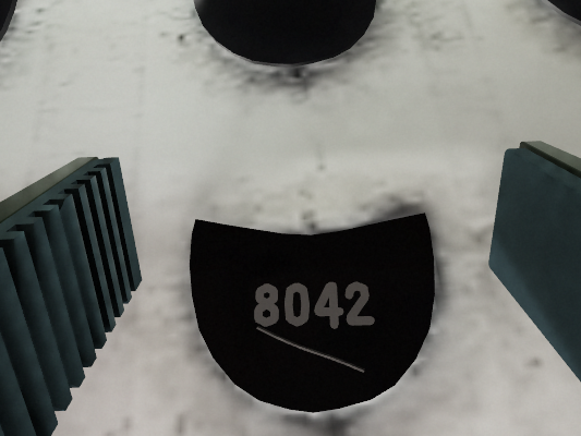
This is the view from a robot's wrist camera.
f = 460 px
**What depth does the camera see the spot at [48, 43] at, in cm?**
13.2cm

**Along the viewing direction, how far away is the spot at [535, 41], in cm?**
12.5cm

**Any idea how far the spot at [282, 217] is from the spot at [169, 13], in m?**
0.073m

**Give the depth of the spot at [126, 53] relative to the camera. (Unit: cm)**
12.9cm

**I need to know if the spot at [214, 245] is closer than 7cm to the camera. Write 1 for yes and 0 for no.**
0

